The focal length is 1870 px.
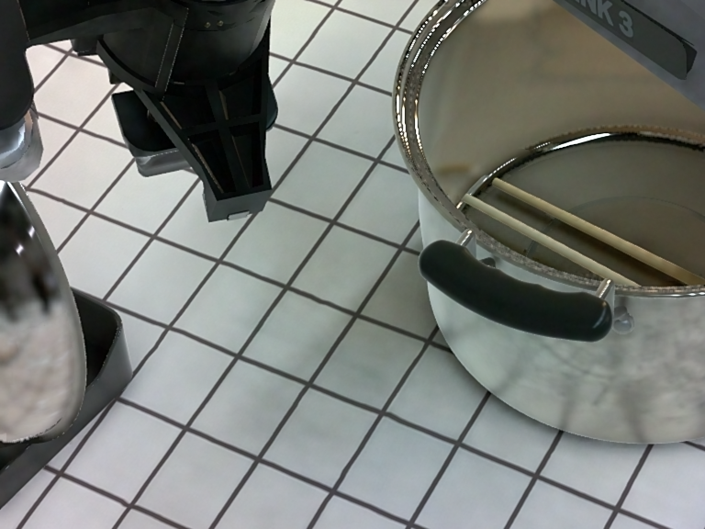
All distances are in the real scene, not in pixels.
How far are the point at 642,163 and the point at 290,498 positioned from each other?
0.870 ft

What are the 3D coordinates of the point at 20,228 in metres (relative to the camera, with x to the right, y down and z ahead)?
(-0.130, -0.014, 0.735)

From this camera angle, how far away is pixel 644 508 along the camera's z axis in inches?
32.77

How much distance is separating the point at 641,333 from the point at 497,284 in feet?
0.30

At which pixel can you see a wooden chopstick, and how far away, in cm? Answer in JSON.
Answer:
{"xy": [648, 259], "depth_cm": 91.4}

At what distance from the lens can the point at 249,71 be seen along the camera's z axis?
630 millimetres

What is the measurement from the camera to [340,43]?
1040 millimetres

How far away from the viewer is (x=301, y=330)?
90.9 cm

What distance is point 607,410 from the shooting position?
830 mm

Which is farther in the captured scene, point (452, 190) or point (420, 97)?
point (452, 190)

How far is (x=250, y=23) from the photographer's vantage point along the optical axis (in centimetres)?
59.7

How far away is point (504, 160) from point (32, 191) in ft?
0.81

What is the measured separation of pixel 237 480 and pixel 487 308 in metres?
0.19

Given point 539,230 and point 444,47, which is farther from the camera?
point 539,230

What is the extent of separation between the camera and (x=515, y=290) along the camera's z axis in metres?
0.72

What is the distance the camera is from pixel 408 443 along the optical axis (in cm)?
86.2

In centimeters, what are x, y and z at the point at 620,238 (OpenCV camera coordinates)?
(13.2, -1.3, 92.4)

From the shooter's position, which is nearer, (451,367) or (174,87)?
(174,87)
